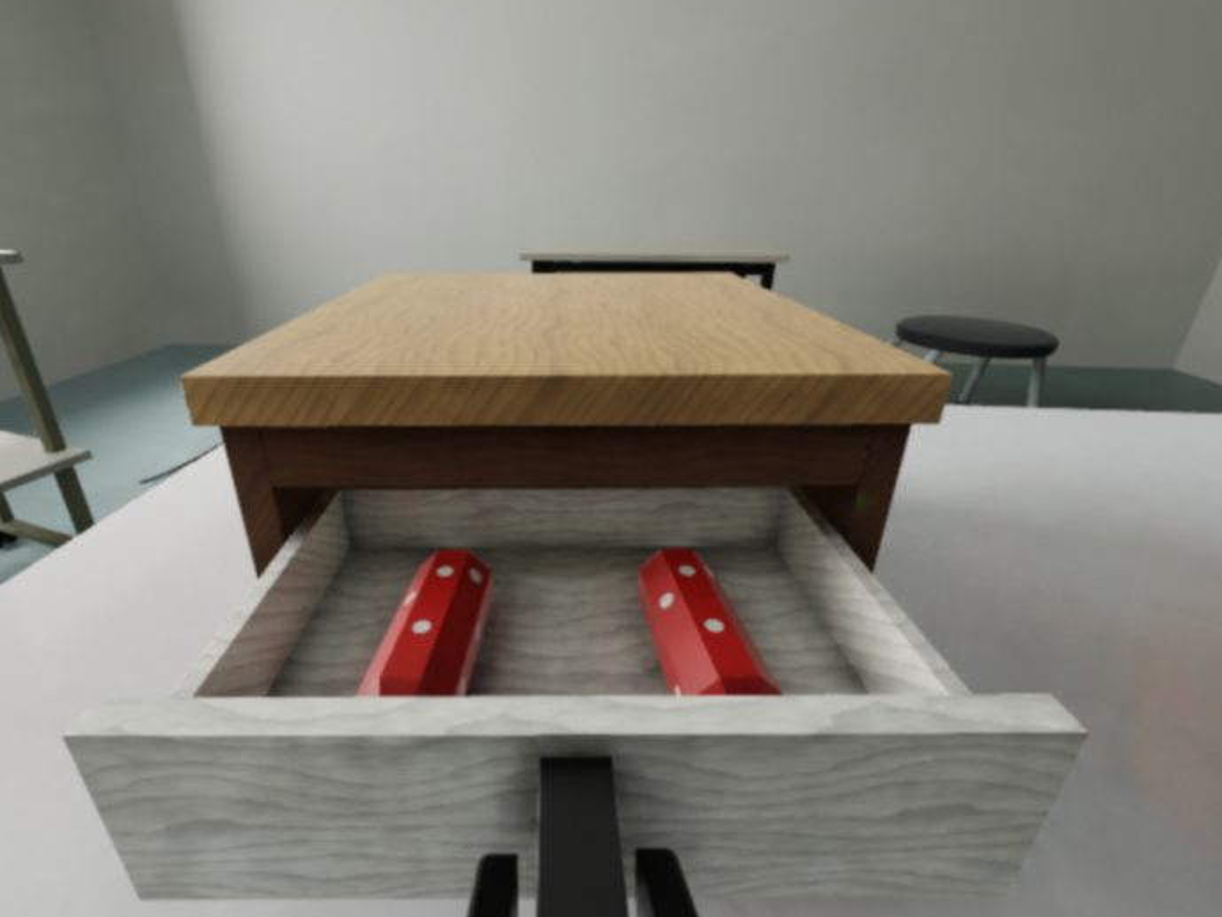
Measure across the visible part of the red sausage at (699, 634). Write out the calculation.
Physical span ≈ 2.4 cm
Edges: (658, 657), (737, 613)
Apparent span = √((737 - 658)² + (657 - 613)²) = 90 px
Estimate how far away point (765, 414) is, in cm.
15.1
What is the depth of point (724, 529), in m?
0.206
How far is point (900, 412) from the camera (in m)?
0.151
